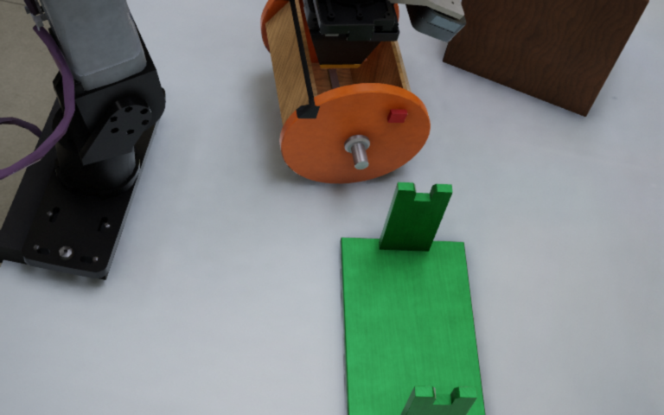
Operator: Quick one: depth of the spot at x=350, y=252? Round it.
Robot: Roughly 82 cm from the viewpoint.
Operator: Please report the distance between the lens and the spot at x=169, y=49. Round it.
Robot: The spot at x=169, y=49 sits about 94 cm away.
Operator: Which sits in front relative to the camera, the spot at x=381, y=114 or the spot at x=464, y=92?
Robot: The spot at x=381, y=114 is closest.
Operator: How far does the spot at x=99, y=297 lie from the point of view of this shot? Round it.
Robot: 78 cm.
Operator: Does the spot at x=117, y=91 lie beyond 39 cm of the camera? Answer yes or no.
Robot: yes
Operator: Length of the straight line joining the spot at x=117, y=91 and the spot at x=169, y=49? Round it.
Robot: roughly 25 cm
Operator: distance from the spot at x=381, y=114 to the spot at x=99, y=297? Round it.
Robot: The distance is about 28 cm.
